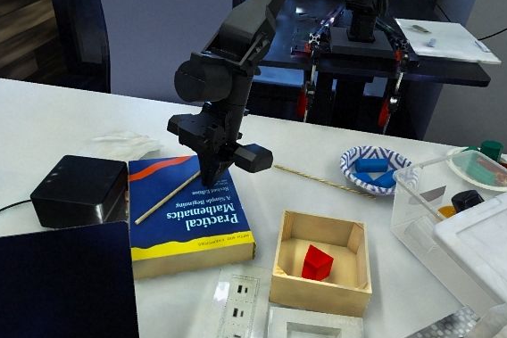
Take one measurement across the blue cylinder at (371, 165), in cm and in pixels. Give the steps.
Real span: about 6.6 cm
Endpoints: (354, 165), (388, 165)
Span in the image = 388 - 354 = 34 px
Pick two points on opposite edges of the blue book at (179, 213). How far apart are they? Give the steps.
Real span: about 18.3 cm
Endpoints: (128, 220), (242, 206)
Span in the image = sqrt((242 - 128)^2 + (220 - 206)^2) = 115 px
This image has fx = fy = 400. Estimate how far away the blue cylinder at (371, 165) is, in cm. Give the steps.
Depth = focal length * real span / span in the image = 400 * 6.6 / 34 = 77.6 cm
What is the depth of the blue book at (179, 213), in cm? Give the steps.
Depth = focal length * real span / span in the image = 400 * 18.3 / 115 = 63.7 cm
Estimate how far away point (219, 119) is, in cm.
60.5
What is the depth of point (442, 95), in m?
1.941
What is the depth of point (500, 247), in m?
0.511
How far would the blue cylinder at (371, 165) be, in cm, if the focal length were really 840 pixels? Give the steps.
Depth = focal length * real span / span in the image = 840 * 6.6 / 34 = 163.1 cm
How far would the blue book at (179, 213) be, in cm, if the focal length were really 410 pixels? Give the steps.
Depth = focal length * real span / span in the image = 410 * 18.3 / 115 = 65.2 cm
